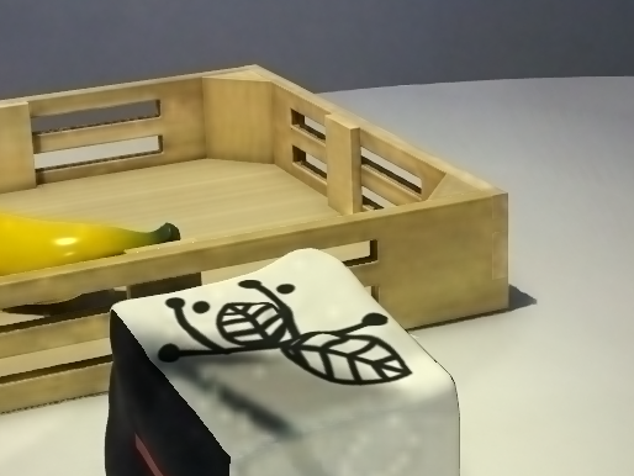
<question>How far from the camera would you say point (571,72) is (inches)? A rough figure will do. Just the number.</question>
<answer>64</answer>
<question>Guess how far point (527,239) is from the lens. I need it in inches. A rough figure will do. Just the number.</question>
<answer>33</answer>
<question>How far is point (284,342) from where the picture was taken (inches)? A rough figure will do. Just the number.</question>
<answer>19</answer>
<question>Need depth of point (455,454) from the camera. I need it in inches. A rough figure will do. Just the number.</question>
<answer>20</answer>
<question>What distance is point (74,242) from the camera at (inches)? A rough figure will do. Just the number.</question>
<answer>29</answer>
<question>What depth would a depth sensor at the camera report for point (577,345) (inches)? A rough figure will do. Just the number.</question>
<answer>28</answer>
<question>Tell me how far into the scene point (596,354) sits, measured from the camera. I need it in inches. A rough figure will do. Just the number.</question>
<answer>27</answer>
